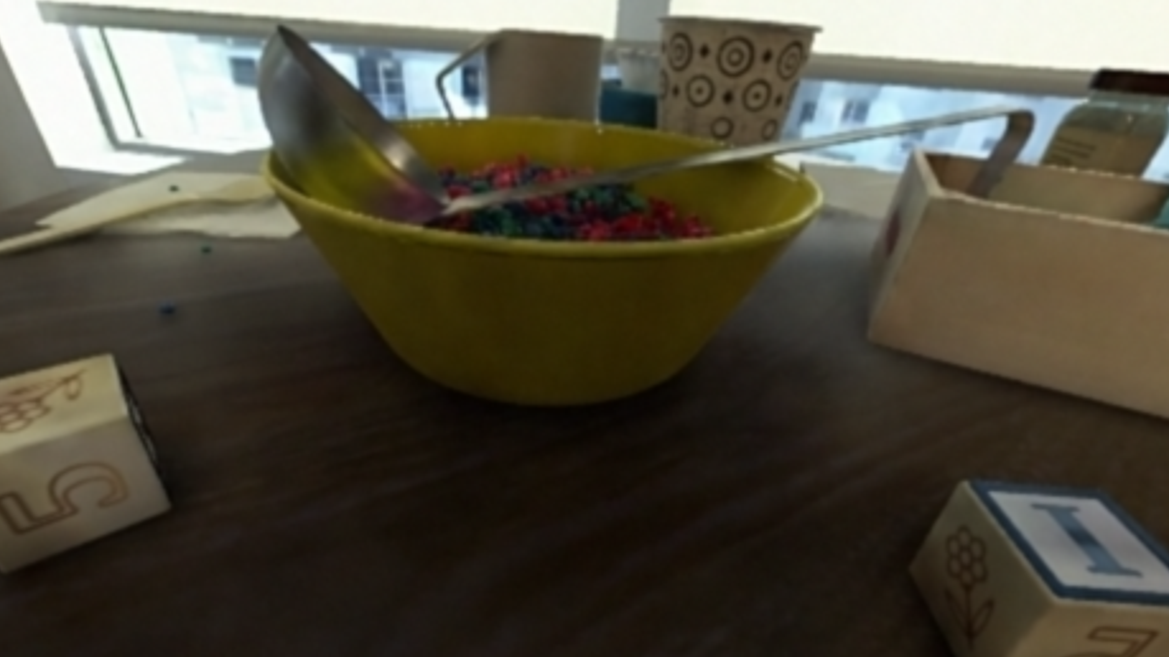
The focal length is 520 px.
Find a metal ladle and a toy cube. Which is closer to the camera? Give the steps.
Metal ladle: pixel (350, 176), depth ≈ 14.1 cm
Toy cube: pixel (62, 441), depth ≈ 10.4 cm
Comparison: 10.4 < 14.1
Closer to the camera: toy cube
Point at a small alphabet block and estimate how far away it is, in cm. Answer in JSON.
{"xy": [1014, 574], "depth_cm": 9.4}
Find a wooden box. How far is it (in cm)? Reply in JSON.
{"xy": [1063, 311], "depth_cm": 18.5}
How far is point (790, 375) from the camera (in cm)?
19.6
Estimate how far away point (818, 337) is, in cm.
22.4
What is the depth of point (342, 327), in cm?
20.5
